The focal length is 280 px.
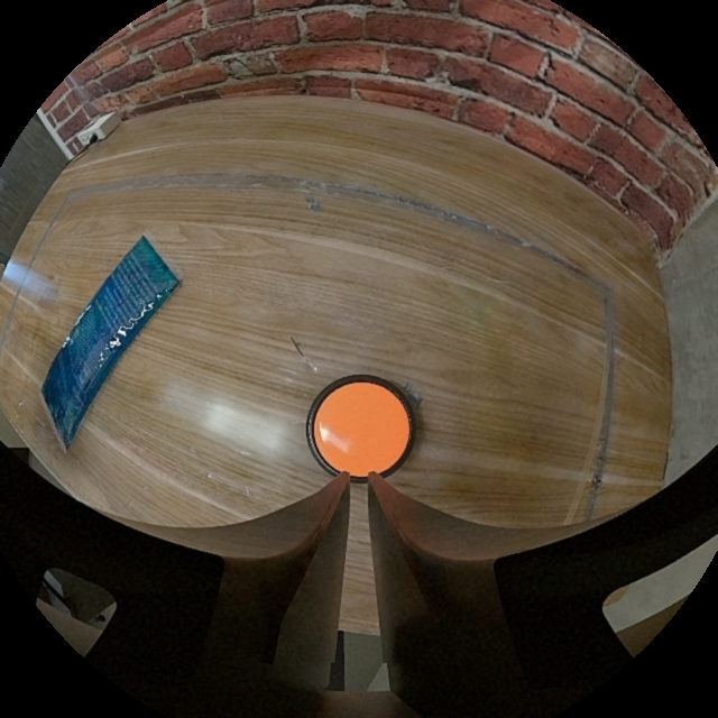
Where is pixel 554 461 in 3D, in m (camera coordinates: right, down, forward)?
(0.213, 0.112, 0.239)

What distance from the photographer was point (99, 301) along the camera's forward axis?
0.24 meters

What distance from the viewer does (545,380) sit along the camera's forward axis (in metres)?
0.26

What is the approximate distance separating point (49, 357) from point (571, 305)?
729 millimetres

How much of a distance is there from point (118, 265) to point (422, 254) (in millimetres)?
377

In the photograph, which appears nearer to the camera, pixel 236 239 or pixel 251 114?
pixel 236 239

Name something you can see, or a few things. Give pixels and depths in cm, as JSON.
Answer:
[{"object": "orange button", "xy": [370, 423], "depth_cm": 20.4}]

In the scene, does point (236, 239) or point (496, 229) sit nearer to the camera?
point (236, 239)

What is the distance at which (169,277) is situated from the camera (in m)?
0.25

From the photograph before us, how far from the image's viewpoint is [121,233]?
273 mm

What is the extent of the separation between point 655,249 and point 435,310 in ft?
1.87

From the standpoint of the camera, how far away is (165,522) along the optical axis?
0.680 ft

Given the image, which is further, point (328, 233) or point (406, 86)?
point (406, 86)

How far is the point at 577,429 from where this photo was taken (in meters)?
0.25

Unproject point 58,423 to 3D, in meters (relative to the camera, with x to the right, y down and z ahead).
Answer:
(-0.396, 0.085, 0.208)

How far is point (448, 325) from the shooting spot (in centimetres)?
26.2

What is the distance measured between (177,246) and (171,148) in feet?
0.85

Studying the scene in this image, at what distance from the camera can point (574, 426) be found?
9.74 inches
